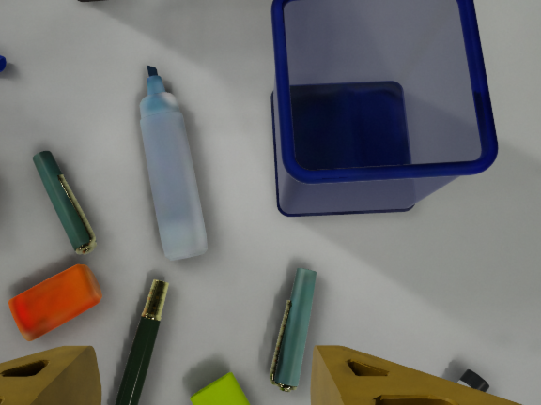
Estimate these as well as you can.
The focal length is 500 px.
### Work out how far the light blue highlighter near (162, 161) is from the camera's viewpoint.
~0.275 metres.

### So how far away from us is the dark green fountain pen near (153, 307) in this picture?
~0.262 metres.

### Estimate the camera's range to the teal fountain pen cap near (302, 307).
~0.264 metres.

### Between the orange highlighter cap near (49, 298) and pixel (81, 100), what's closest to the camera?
The orange highlighter cap near (49, 298).

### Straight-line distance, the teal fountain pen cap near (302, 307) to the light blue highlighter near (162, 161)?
~0.110 metres.

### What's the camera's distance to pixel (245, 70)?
~0.304 metres.

